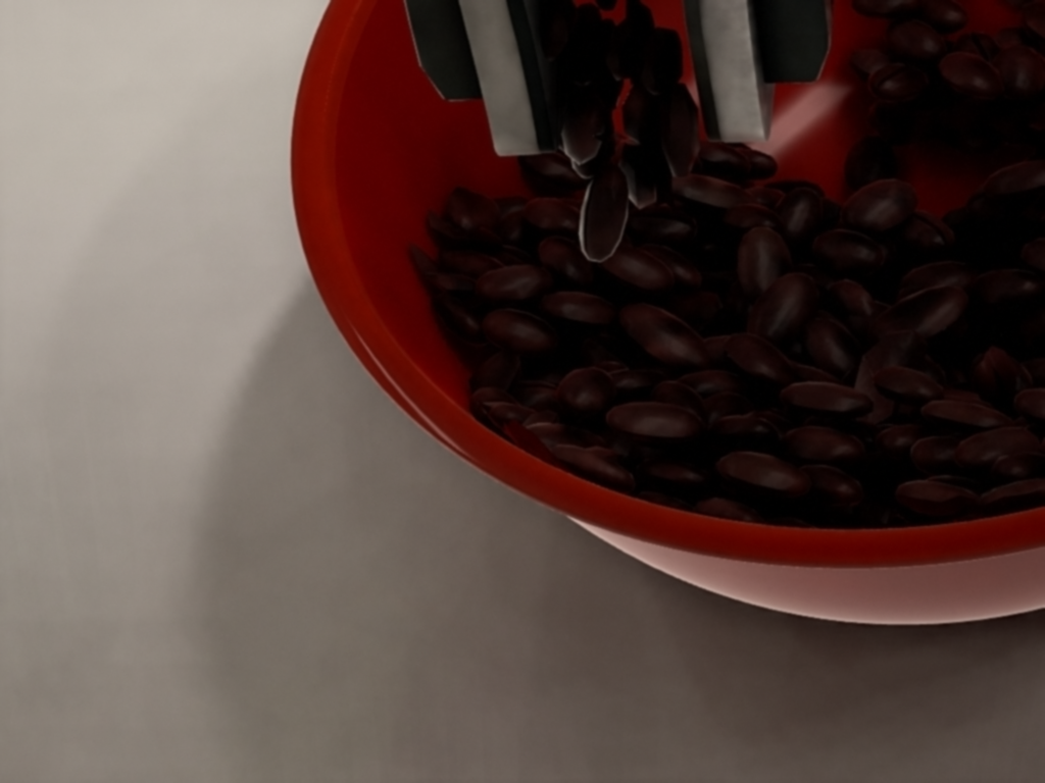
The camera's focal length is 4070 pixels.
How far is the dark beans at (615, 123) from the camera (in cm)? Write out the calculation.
Real size ≈ 1.5 cm
Edges: (562, 133), (697, 109)
Size in pixels = sqrt((697 - 562)^2 + (133 - 109)^2) = 137 px
Depth = focal length * real size / size in pixels = 4070 * 1.5 / 137 = 44.6 cm
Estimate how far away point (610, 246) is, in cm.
43.9
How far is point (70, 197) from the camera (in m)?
0.626
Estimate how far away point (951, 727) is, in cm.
53.3
